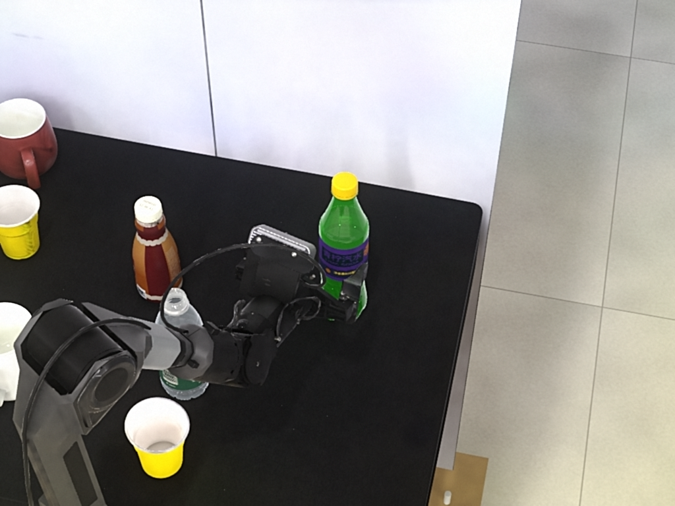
1. If I drew a straight line from the brown coffee bottle at pixel (161, 248) to the yellow cup at pixel (149, 436), how long would it be (m)? Number only.
0.24
2. Straight-line distance, pixel (459, 374) to pixel (113, 82) (m)? Number only.
0.76
3. Need depth of pixel (113, 82) from the camera. (Unit: m) Number only.
1.82
